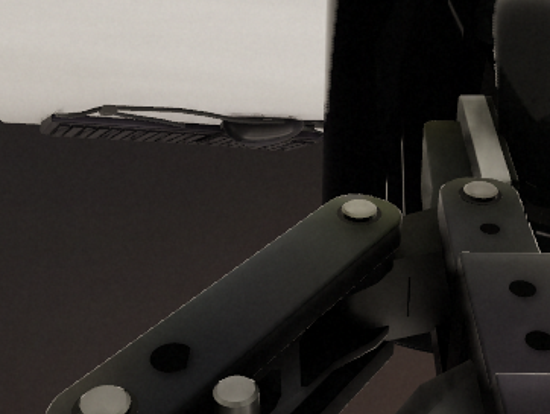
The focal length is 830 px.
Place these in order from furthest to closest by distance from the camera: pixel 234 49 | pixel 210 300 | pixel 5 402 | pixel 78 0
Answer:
pixel 5 402
pixel 234 49
pixel 78 0
pixel 210 300

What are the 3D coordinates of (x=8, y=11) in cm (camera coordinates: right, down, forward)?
(-17.0, -12.5, 53.5)

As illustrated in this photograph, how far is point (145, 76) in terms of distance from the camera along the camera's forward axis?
0.818m

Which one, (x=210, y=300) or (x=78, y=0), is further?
(x=78, y=0)

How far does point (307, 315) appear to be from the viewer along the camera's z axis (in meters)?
0.101

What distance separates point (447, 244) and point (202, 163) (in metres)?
1.857

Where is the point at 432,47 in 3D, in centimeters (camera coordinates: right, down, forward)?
(3.4, -3.4, 17.7)

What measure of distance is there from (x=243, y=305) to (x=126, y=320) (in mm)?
1873

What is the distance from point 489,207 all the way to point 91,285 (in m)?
1.852

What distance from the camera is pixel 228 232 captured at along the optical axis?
6.476 ft

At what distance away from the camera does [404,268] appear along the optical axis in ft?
0.388

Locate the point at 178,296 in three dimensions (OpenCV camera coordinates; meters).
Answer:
(-0.224, 0.207, 1.951)

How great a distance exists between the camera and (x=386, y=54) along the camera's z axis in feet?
0.604

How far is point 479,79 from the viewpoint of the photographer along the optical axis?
0.575 feet

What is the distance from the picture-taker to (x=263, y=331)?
9.5 cm

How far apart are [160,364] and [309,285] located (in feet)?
0.071

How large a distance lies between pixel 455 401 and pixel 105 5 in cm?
45.8

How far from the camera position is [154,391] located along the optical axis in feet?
0.286

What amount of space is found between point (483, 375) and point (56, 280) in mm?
1882

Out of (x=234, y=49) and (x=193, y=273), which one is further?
(x=193, y=273)

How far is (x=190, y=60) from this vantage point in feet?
2.304

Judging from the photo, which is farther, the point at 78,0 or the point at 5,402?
the point at 5,402

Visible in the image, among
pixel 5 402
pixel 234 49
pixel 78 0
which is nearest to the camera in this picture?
pixel 78 0
